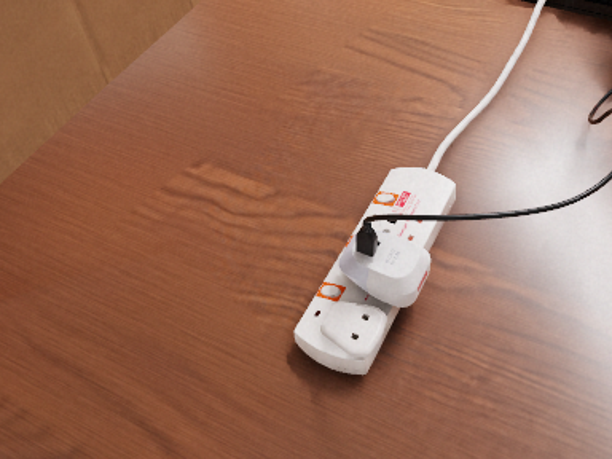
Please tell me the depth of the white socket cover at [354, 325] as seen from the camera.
Depth: 50.9 cm.
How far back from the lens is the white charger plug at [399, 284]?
It's about 50.0 cm away.
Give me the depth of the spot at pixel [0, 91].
It's 65.7 cm away.
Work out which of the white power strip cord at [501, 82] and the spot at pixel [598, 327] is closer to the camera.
That's the spot at pixel [598, 327].
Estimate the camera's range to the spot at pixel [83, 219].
Roughly 65.4 cm.
